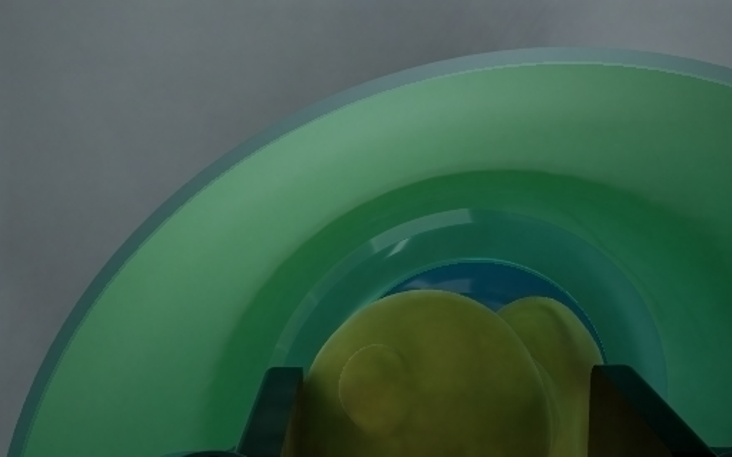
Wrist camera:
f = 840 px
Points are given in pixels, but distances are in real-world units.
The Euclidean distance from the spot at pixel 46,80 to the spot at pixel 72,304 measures 5.1 cm.
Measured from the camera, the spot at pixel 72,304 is 19.4 cm away.
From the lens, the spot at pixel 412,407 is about 12.0 cm away.
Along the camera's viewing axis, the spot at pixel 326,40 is 18.4 cm out.
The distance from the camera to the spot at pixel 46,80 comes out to 18.5 cm.
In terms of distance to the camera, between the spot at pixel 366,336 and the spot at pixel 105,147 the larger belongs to the spot at pixel 105,147.
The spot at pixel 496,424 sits 12.4 cm from the camera.
